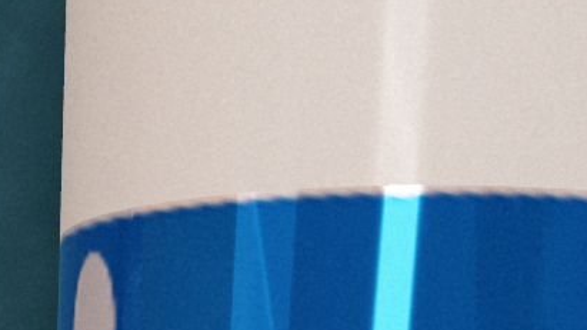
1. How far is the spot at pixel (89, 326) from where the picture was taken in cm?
14.5cm
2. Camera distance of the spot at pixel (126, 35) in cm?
14.5cm
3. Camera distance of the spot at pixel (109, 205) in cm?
14.4cm
